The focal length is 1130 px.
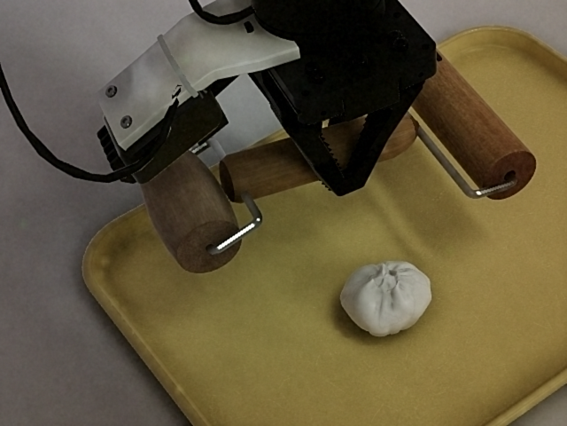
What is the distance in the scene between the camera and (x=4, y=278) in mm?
602

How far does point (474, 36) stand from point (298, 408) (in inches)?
10.89

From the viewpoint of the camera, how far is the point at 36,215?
63.2 cm

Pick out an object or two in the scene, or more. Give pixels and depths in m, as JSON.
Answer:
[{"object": "white dough bun", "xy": [377, 295], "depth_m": 0.538}, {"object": "wooden double-ended rolling pin", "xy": [204, 209], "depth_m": 0.518}]

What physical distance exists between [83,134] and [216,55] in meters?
0.221

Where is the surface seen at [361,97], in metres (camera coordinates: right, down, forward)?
(0.032, -0.048, 0.467)

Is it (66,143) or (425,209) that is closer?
(425,209)

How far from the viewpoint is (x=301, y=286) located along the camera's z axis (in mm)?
577

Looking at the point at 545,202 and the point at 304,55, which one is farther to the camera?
the point at 545,202

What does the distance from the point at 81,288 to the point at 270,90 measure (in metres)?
0.169

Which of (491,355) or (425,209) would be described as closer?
(491,355)

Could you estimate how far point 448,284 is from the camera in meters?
0.569

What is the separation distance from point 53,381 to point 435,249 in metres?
0.204

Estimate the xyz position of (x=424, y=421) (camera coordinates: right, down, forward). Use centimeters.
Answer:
(6.5, 9.5, 51.7)

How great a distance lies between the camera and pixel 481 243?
58.6 cm

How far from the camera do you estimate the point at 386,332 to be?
54.0 centimetres

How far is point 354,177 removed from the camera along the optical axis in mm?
545

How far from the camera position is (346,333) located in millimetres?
554
